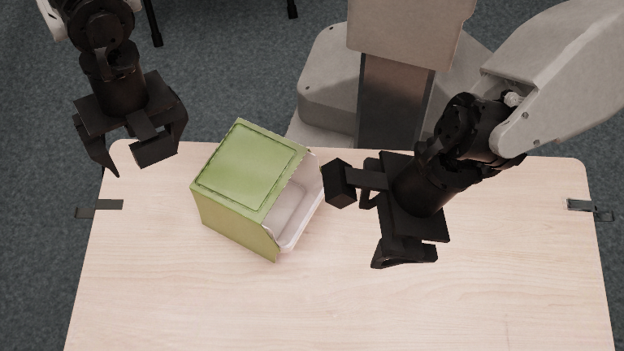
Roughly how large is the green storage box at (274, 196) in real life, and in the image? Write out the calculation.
Real span: about 17.5 cm
Edges: (209, 158), (310, 218)
Apparent span = sqrt((310 - 209)^2 + (218 - 158)^2) = 117 px
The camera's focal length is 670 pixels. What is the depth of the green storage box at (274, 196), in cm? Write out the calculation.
Depth = focal length * real span / apparent span = 670 * 17.5 / 117 = 100.2 cm
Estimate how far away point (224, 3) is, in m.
2.118
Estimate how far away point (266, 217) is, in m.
1.068
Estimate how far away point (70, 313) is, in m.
1.642
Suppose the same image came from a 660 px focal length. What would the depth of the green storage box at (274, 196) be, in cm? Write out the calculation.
Depth = focal length * real span / apparent span = 660 * 17.5 / 117 = 98.7 cm
